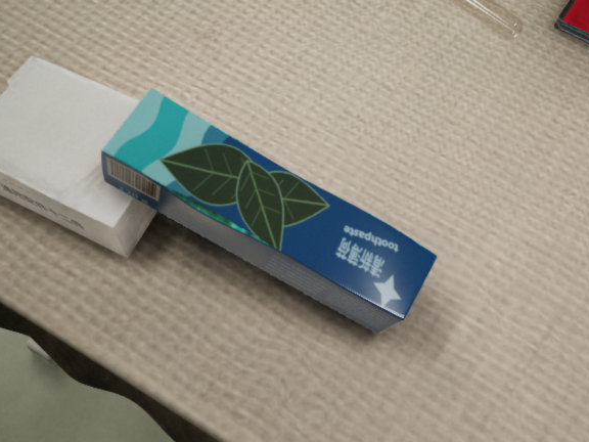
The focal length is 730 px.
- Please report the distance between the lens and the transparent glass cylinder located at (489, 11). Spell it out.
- twenty-three inches
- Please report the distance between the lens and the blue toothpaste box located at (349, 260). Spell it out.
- seventeen inches
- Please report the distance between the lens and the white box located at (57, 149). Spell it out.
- nineteen inches
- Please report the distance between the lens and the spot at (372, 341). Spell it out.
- eighteen inches
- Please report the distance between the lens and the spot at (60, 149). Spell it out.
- nineteen inches
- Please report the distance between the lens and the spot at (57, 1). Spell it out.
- twenty-four inches
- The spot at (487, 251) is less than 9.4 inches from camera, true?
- no
